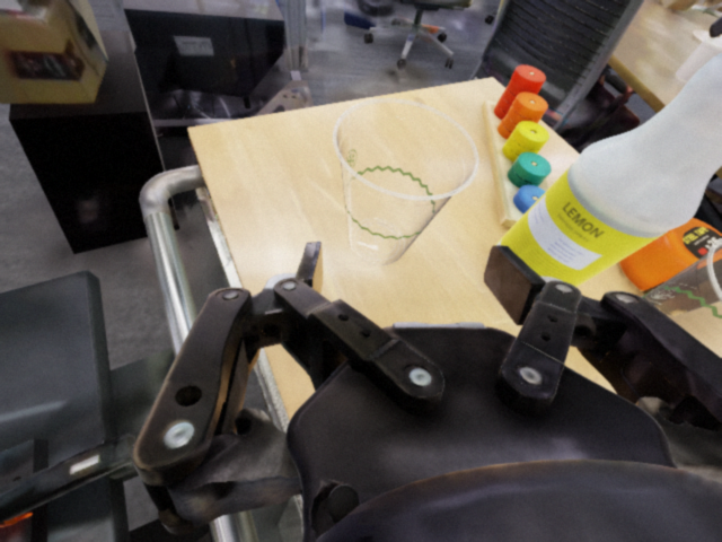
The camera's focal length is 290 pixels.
* **the yellow disc at (525, 130) z distance from camera:** 329 mm.
* **the wooden stacking toy at (507, 189) z distance from camera:** 324 mm.
* **the green disc at (531, 173) z distance from camera:** 310 mm.
* **the red disc at (529, 82) z distance from camera:** 346 mm.
* **the point at (680, 119) z distance from camera:** 140 mm.
* **the point at (253, 272) z distance from camera:** 248 mm.
* **range to the point at (454, 535):** 30 mm.
